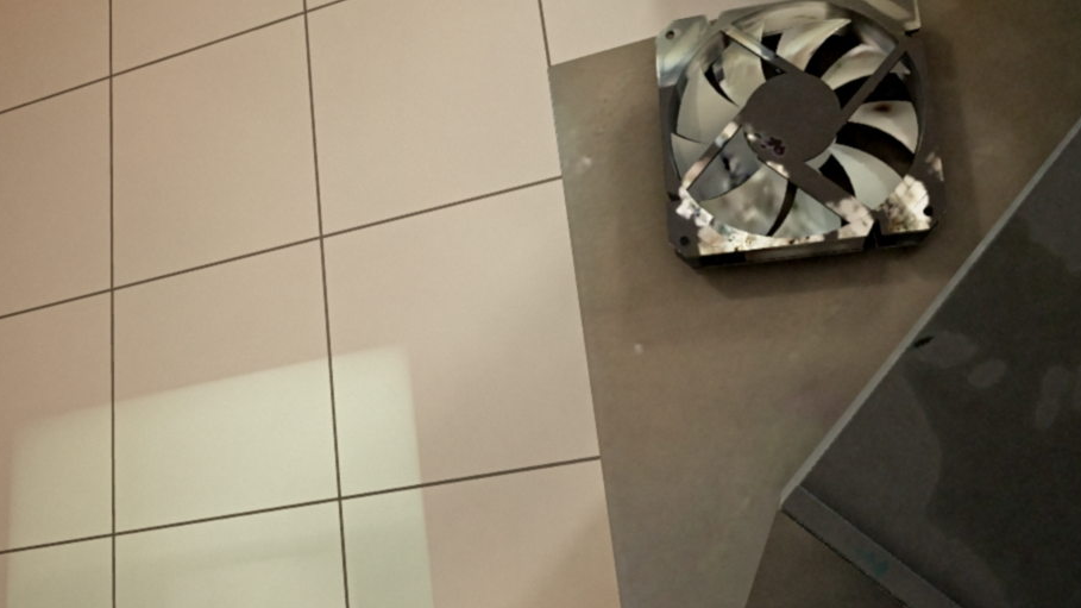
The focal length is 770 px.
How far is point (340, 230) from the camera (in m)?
1.334
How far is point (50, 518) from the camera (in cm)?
138.9
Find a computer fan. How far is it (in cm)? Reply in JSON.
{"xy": [771, 125], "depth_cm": 35.4}
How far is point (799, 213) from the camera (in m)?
0.352
